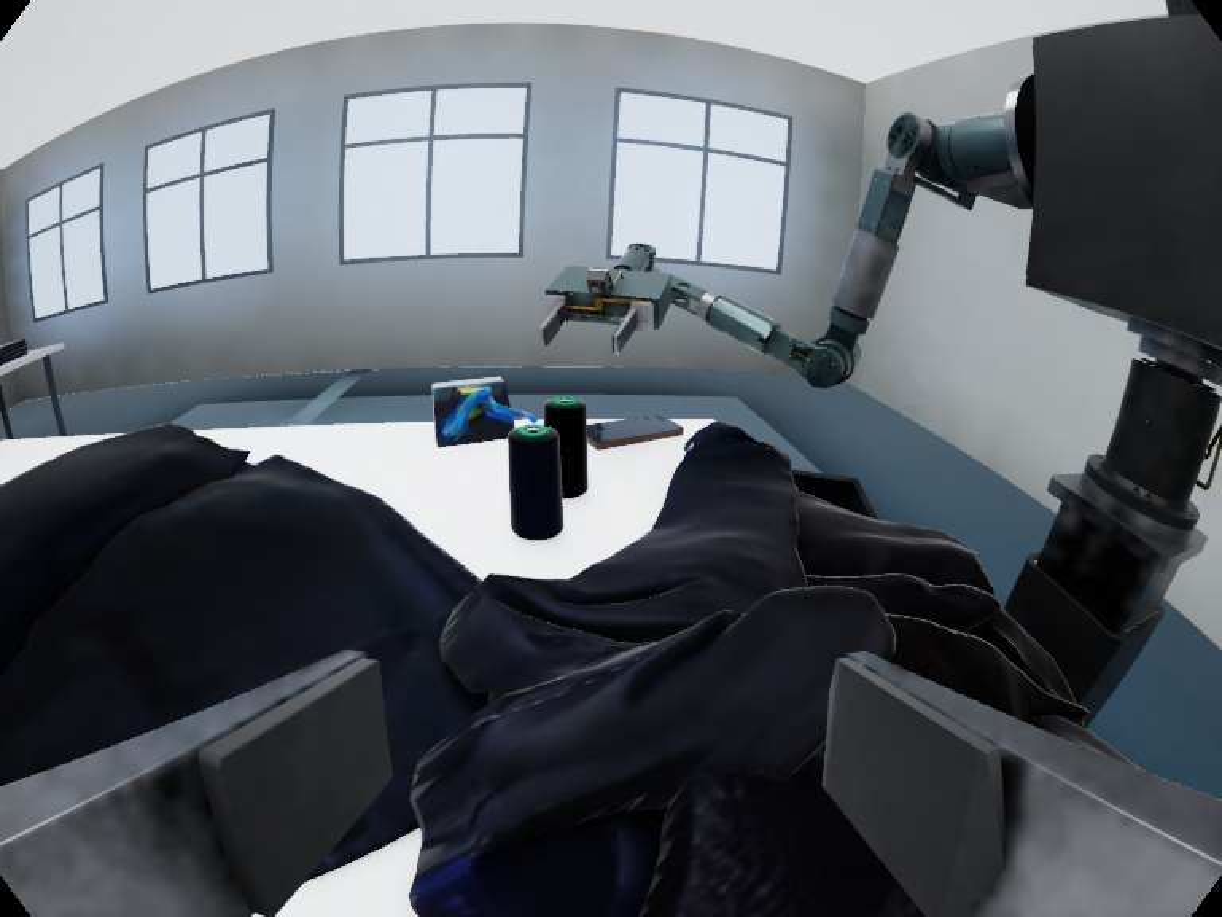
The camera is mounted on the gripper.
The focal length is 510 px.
> I'd like to know the width of the black thread cone near 525,499. [cm]
about 5.0 cm
> Estimate depth: the black thread cone near 525,499. [cm]
about 48.0 cm
> Identify whichever of the folded garment near 174,462 and the black smartphone near 626,429 lies farther from the camera.
the black smartphone
> Determine the length of the black thread cone near 525,499. [cm]
about 11.4 cm
